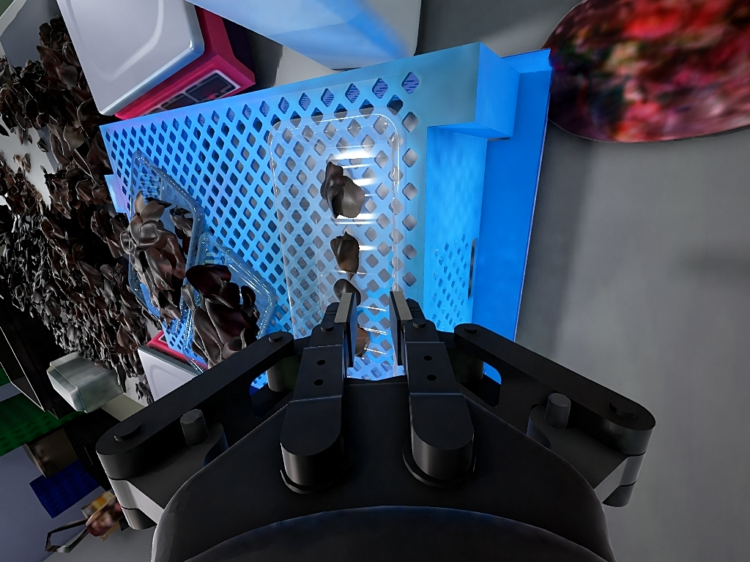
<question>What is the remaining forward travel for the fingers to reach the upturned blue crate @ (458, 108)? Use a full sentence.</question>
<answer>Only counting the approach direction, the upturned blue crate @ (458, 108) is forward of the fingertip plane by 3.3 inches.</answer>
<question>How much left-right adjustment before the fingers are lined up with the clear tray @ (341, 139)? Use a full sentence.</question>
<answer>Taken left-right from the claw, the clear tray @ (341, 139) is located 0.9 inches to the left.</answer>
<question>fingers -> pixel (687, 39): lateral, vertical, depth? Use a full sentence.</question>
<answer>To bring the fingertips to pixel (687, 39), the gripper must move 9.2 inches to the right, 6.4 inches up and 4.8 inches forward.</answer>
<question>I need to know whether pixel (638, 146) is less than 20 inches from the hand's fingertips. Return a boolean.</question>
<answer>True</answer>
